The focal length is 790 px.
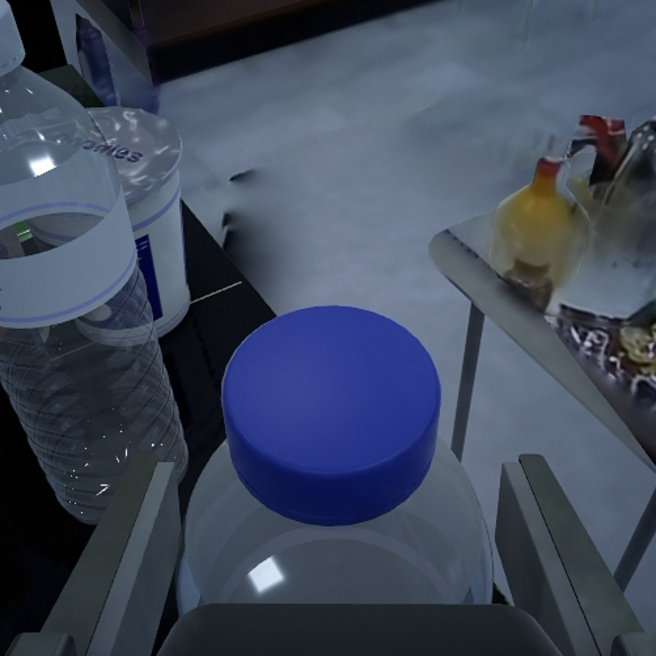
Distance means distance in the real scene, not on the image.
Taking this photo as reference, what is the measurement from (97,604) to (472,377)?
1.245 meters

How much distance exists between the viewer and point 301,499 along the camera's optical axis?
0.337ft

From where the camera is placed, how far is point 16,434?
403mm

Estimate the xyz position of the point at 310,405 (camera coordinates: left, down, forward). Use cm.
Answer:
(0.2, 1.0, 10.5)

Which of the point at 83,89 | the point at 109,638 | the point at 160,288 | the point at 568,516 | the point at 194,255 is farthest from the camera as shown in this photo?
the point at 83,89

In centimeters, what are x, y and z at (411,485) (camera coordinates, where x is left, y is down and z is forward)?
(-1.1, 2.2, 10.8)

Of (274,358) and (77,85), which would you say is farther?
(77,85)

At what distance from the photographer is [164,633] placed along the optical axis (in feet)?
1.115

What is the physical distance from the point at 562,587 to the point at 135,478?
71mm

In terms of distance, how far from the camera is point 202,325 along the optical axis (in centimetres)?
47.2

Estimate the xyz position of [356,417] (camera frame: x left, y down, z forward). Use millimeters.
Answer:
(-4, 12, 103)

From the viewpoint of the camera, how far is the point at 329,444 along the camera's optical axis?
10.1 centimetres

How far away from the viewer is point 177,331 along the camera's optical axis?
469mm

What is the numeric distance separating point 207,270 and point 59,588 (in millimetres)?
222

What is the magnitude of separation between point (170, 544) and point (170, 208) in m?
0.303

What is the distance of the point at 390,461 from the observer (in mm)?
100

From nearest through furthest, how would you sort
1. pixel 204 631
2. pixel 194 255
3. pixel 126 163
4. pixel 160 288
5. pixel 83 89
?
pixel 204 631, pixel 126 163, pixel 160 288, pixel 194 255, pixel 83 89

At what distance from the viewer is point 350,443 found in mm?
101

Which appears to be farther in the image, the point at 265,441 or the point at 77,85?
the point at 77,85

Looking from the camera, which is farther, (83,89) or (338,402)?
(83,89)

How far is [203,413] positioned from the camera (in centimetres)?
42.5

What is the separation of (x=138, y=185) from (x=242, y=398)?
304 millimetres
